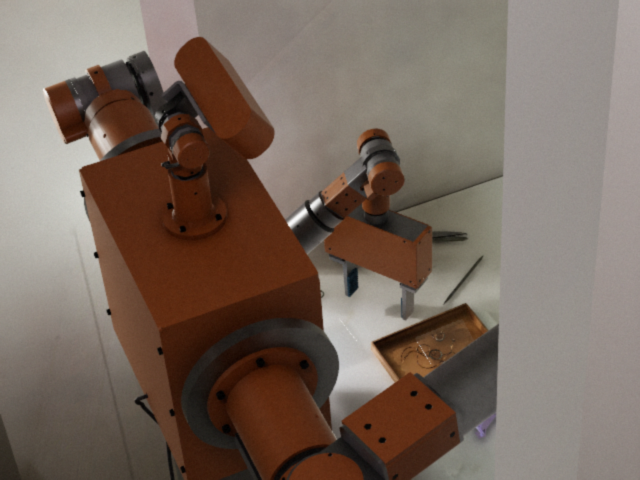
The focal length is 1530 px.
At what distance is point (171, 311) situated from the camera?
1508 millimetres

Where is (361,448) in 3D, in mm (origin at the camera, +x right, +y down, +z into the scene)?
(37, 187, 1378)

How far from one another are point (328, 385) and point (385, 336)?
2.237 feet

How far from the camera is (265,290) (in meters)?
1.521

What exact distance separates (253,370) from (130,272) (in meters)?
0.162

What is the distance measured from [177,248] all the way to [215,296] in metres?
0.083

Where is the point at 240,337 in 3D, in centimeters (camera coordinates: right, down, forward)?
(-7.7, 9.5, 149.4)

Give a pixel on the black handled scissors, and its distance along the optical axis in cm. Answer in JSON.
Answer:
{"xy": [441, 237], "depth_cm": 242.7}

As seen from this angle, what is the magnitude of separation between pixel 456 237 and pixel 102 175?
892 mm

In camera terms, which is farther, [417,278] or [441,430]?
[417,278]

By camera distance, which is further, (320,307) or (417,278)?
(417,278)

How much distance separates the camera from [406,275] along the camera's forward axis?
7.159 feet

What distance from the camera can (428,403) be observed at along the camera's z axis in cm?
139.6

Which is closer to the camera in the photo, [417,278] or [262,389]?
[262,389]

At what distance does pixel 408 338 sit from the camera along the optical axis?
7.477 ft

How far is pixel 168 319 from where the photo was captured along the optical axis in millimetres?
1500

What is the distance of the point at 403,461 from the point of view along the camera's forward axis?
1.373 meters

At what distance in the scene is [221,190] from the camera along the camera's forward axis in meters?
1.633
